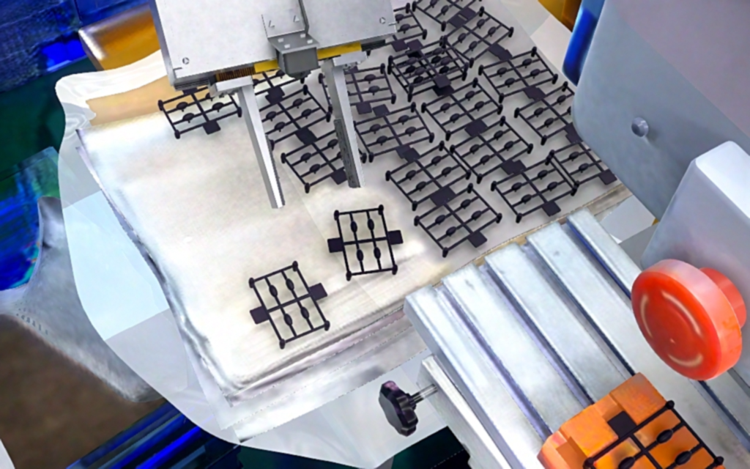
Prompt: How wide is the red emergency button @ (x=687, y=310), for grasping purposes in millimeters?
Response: 33 mm

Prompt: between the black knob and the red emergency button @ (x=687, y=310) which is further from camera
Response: the black knob

